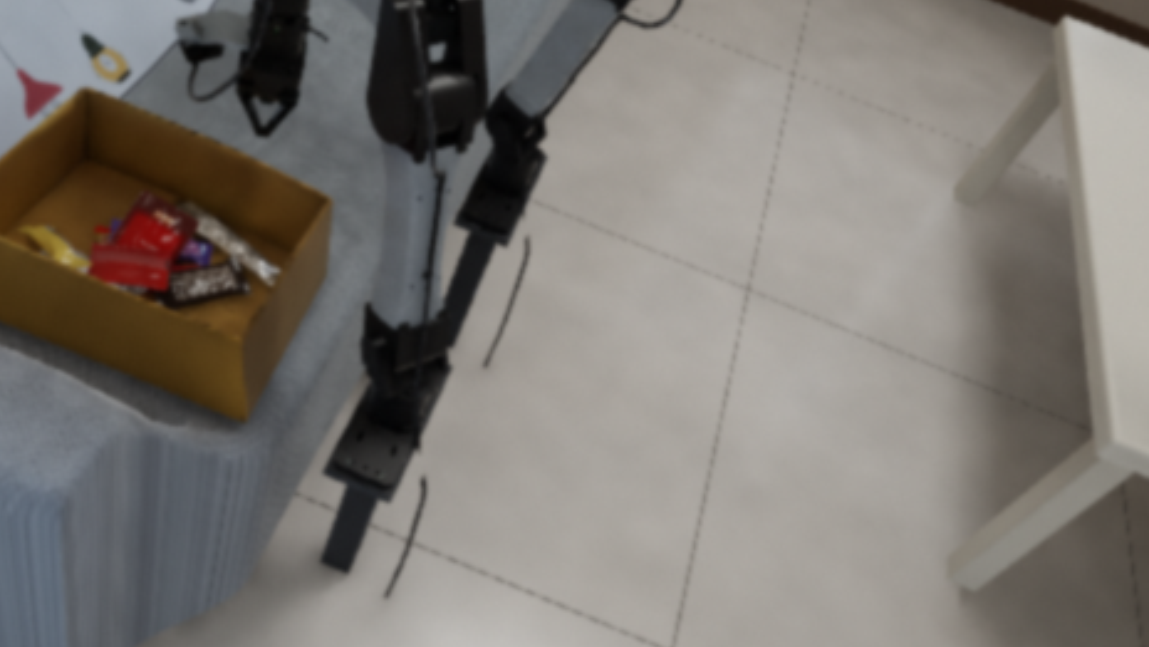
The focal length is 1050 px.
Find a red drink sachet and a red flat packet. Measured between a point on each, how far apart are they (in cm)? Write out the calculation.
Red drink sachet: at (149, 211), depth ≈ 117.5 cm
Red flat packet: at (132, 259), depth ≈ 114.5 cm
Difference in the image plane ≈ 5.8 cm
Depth difference = 117.5 - 114.5 = 3.0 cm
Straight-line distance = sqrt(difference in the image plane^2 + depth difference^2) = sqrt(5.8^2 + 3.0^2) = 6.5 cm
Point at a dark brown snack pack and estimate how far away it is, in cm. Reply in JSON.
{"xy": [231, 271], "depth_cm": 119.5}
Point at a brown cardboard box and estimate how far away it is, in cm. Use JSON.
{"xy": [224, 350], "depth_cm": 103.0}
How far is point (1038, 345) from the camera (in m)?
2.082
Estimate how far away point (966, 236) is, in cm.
225.1
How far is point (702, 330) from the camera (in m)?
1.887
